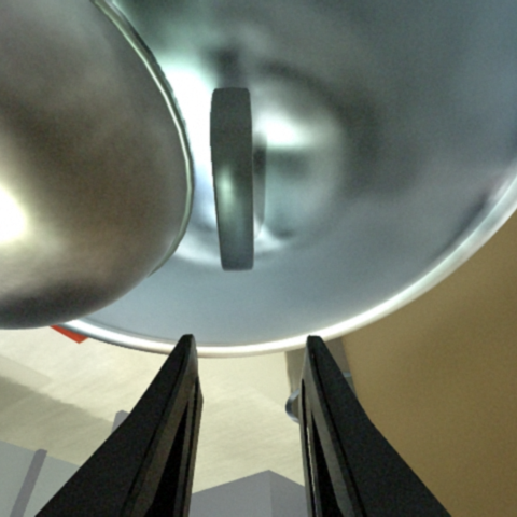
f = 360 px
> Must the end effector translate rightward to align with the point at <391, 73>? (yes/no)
Yes.
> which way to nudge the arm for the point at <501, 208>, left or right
Right.
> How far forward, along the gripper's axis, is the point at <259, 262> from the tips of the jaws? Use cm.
About 11.6 cm.
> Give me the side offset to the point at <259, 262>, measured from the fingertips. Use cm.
Right by 0.5 cm.
